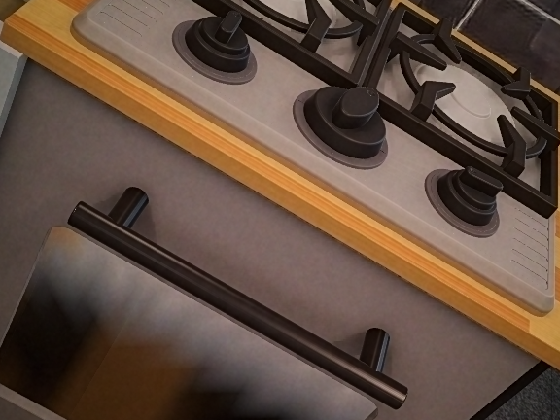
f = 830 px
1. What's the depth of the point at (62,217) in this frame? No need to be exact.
19 inches.
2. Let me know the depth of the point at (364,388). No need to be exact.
17 inches.
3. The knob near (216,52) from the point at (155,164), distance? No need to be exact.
3 inches.
